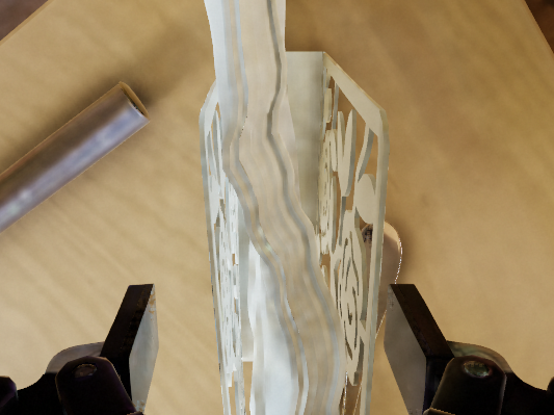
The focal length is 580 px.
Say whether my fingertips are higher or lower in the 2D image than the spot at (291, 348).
Higher
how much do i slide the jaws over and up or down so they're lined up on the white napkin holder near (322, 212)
2.4 centimetres to the right, then 0.1 centimetres up
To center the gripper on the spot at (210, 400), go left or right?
Left
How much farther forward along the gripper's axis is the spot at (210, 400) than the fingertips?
Roughly 10.9 centimetres
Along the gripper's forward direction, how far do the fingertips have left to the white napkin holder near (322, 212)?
Roughly 7.3 centimetres
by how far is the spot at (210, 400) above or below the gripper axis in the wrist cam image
12.1 centimetres down
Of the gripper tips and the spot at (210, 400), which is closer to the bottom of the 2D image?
The spot at (210, 400)
